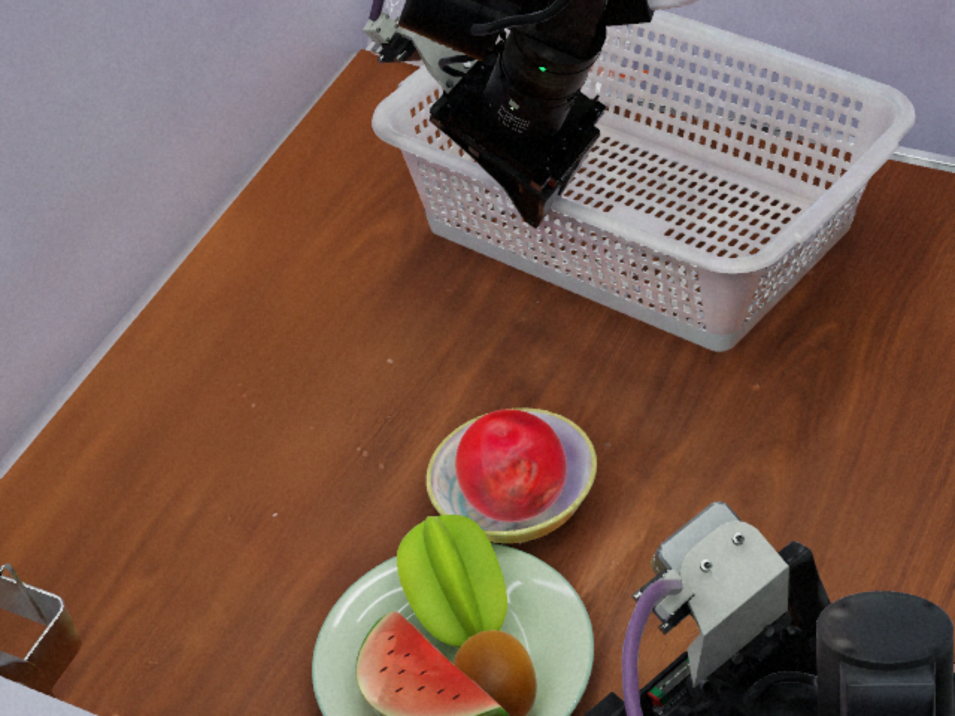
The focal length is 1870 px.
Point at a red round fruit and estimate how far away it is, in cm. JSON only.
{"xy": [500, 475], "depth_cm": 127.7}
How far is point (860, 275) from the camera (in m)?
1.46
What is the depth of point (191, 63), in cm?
153.2
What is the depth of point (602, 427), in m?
1.38
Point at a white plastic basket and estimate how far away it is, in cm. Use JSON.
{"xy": [824, 215], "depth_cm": 129.3}
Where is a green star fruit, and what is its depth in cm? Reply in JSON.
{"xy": [446, 585], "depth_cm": 121.9}
